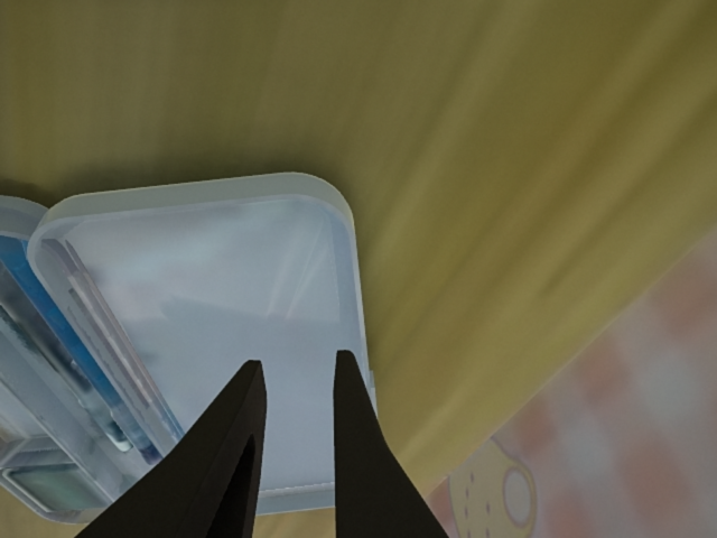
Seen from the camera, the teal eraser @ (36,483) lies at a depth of 25.0cm.
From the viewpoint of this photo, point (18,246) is 16.2cm away.
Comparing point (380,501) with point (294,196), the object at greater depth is point (294,196).
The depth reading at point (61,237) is 15.6cm.
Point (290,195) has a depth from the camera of 14.1cm.
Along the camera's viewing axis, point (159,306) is 18.1cm out.
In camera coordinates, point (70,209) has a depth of 14.3cm.
